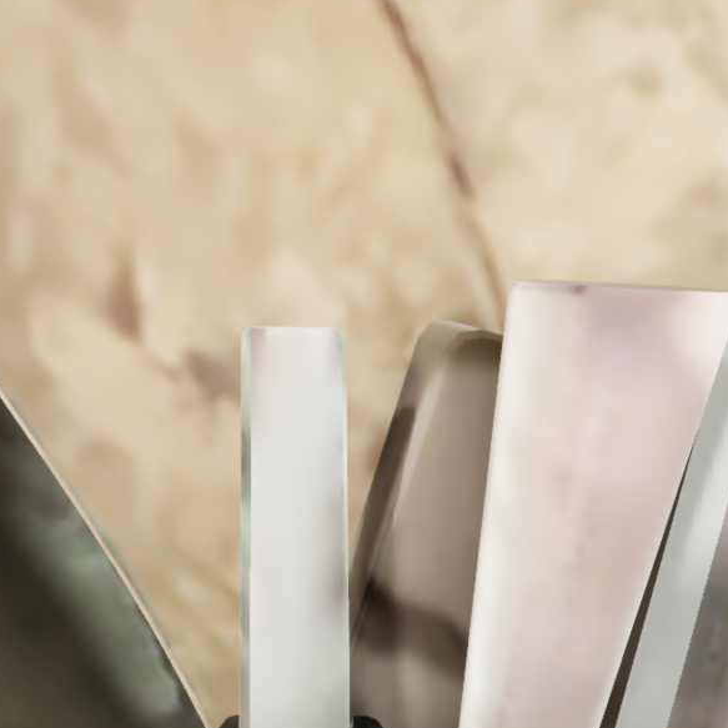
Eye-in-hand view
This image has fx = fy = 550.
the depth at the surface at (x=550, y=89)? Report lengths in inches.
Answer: 3.7
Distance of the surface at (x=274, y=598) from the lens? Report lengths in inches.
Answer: 2.6
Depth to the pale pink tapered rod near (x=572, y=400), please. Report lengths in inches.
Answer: 2.3
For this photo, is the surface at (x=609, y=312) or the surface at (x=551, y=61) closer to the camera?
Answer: surface at (x=609, y=312)
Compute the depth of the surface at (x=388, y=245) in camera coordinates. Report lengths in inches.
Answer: 3.7
